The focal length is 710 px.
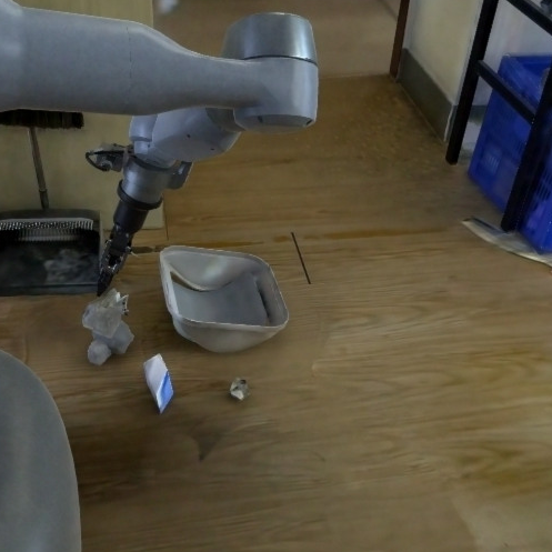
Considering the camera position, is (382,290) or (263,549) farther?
(382,290)

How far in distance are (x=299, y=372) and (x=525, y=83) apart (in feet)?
3.136

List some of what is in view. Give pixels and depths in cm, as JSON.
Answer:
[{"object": "crumpled scrap", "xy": [109, 337], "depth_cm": 130.8}, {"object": "dustpan", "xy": [51, 259], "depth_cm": 161.1}]

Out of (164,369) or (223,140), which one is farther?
(164,369)

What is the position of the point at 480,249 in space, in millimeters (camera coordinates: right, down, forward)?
(506, -66, 1743)

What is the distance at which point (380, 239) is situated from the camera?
1752 mm

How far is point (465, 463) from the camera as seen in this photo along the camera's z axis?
48.35 inches

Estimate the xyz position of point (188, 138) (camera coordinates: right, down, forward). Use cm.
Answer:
(-10.9, -17.0, 90.0)

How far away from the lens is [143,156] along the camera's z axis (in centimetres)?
106.6

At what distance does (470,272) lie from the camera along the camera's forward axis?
65.60 inches

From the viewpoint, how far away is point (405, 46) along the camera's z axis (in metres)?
2.408

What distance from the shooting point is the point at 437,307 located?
61.44 inches

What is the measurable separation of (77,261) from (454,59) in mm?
1227

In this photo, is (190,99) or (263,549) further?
(263,549)

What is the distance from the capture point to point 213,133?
87.9cm

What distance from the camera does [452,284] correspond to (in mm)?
1626

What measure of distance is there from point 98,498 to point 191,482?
0.150 metres

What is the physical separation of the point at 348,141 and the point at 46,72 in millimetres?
1564
